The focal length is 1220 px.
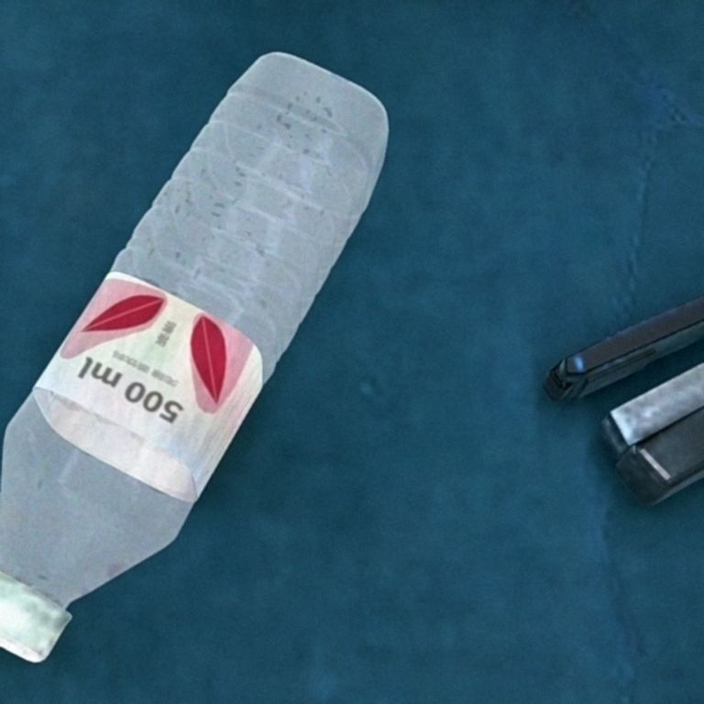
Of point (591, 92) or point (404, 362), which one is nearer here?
point (404, 362)

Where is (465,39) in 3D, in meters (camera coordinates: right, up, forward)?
(0.047, 0.130, 0.508)

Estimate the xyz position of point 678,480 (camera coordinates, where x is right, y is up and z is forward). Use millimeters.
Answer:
(110, -43, 411)

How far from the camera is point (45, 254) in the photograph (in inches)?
18.01

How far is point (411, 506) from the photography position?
1.410 feet

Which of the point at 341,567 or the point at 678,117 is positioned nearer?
the point at 341,567

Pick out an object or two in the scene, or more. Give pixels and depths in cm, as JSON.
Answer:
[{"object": "clear plastic bottle", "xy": [280, 202], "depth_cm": 40.4}]

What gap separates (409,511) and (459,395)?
48mm

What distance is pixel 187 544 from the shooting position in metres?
0.42

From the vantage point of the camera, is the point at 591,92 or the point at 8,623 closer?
the point at 8,623

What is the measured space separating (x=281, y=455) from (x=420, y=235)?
0.340 feet

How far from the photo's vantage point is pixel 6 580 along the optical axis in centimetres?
36.6

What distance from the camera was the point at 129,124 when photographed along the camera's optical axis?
0.48 metres

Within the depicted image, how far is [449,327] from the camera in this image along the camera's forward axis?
1.500ft

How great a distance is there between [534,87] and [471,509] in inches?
7.14

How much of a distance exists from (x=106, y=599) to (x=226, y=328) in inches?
4.06

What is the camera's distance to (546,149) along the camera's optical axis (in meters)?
0.49

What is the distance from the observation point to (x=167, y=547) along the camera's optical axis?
0.42 meters
